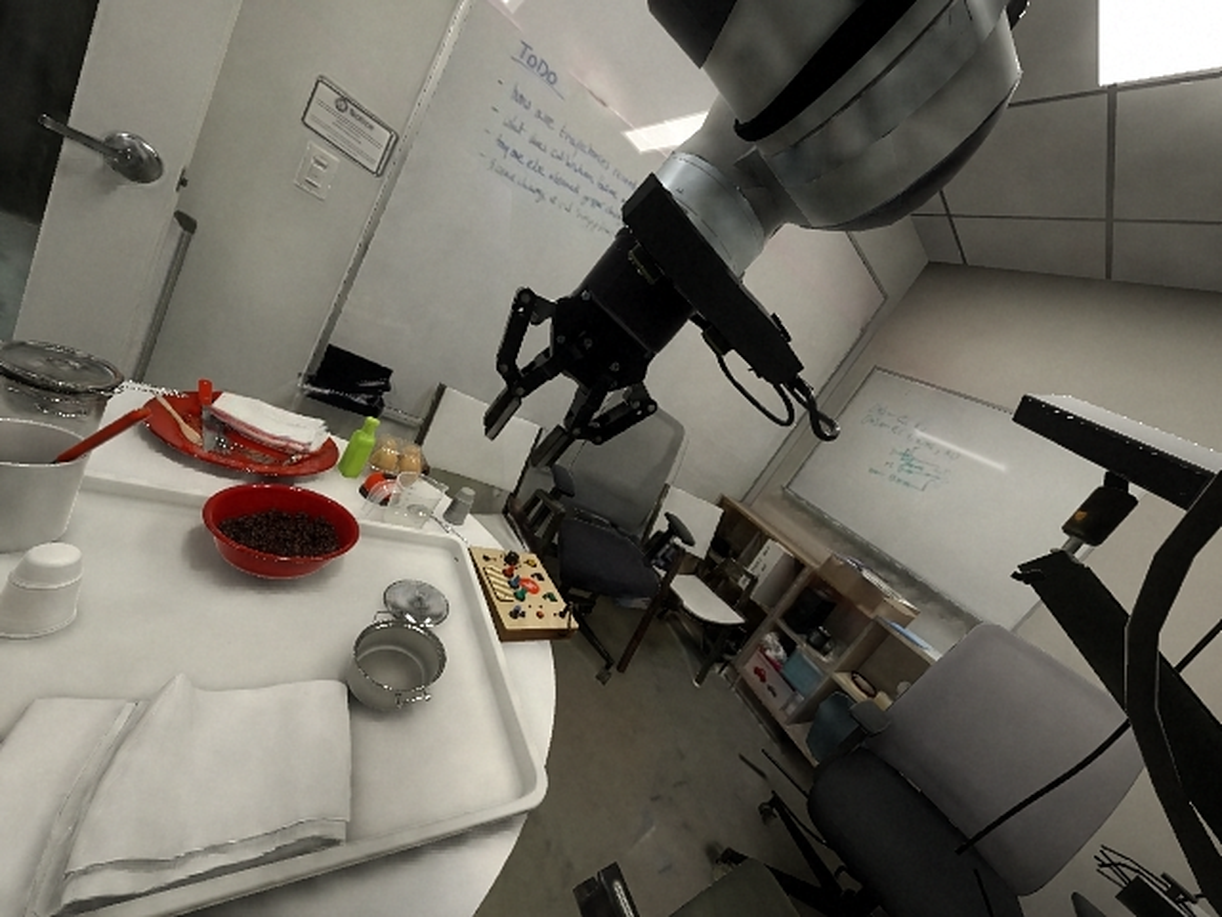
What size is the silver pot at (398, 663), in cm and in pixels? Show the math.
Real size ≈ 10.0 cm
Opposite edges: (378, 708), (413, 621)
Size in pixels = √((413 - 378)² + (708 - 621)²) = 94 px
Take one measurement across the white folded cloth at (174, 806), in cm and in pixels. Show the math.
Real size ≈ 13.8 cm
Opposite edges: (154, 693), (188, 884)
Size in pixels = √((188 - 154)² + (884 - 693)²) = 194 px
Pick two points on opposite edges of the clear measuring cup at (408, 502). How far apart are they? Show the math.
Real size ≈ 10.1 cm
Opposite edges: (374, 485), (431, 514)
Size in pixels = √((431 - 374)² + (514 - 485)²) = 64 px
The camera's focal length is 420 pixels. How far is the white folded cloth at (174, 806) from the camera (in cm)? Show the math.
Depth = focal length × real size / size in pixels = 420 × 13.8 / 194 = 29.9 cm
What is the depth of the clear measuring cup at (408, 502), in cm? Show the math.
Depth = focal length × real size / size in pixels = 420 × 10.1 / 64 = 66.3 cm
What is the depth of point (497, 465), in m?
1.73
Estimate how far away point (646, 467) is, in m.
1.95
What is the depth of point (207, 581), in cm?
46.3
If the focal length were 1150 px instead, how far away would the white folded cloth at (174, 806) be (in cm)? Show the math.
Depth = focal length × real size / size in pixels = 1150 × 13.8 / 194 = 81.8 cm
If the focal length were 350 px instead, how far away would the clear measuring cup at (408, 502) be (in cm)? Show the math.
Depth = focal length × real size / size in pixels = 350 × 10.1 / 64 = 55.2 cm
